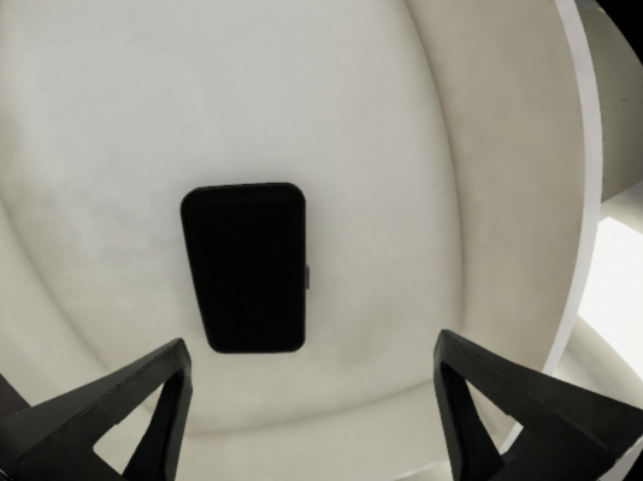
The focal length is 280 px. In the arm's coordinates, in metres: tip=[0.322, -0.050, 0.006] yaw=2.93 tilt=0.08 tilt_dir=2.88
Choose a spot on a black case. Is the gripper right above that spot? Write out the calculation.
Black case: pixel (223, 253)
Going straight down, the gripper lands at: (299, 275)
Offset right in the image: about -0.038 m
Offset up in the image: about 0.017 m
Image right, in the arm's axes = (cos(yaw), sin(yaw)) = (cos(2.93), sin(2.93)) = (-0.978, 0.210)
Image up, in the arm's axes = (-sin(yaw), cos(yaw)) = (-0.210, -0.978)
Move = offset right * image right + offset up * image up = -0.038 * (-0.978, 0.210) + 0.017 * (-0.210, -0.978) = (0.034, -0.025) m
Goal = tip + move = (0.322, -0.050) + (0.034, -0.025) = (0.356, -0.075) m
Distance to move = sqrt(0.034^2 + (-0.025)^2) = 0.042 m
Lined up (within 0.02 m)? 0.042 >= 0.02, so no
